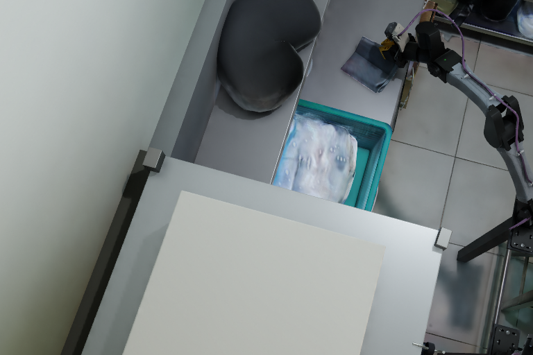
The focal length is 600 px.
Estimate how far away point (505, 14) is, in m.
2.720
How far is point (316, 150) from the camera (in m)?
1.739
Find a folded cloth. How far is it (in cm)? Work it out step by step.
Pixel: (362, 68)
Edge pixels: (353, 52), (391, 78)
Apparent size = sqrt((391 - 353)**2 + (78 - 52)**2) = 46 px
Real size ~ 14.9 cm
Distance = focal length * real size / apparent size = 600 * 14.9 / 46 = 194.3 cm
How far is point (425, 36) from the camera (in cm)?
170.8
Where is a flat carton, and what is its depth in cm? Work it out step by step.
Pixel: (225, 335)
Edge pixels: (145, 289), (360, 348)
Apparent size = sqrt((360 - 145)**2 + (348 - 289)**2) = 223 px
Real size ~ 34.9 cm
Distance = focal length * real size / apparent size = 600 * 34.9 / 223 = 93.9 cm
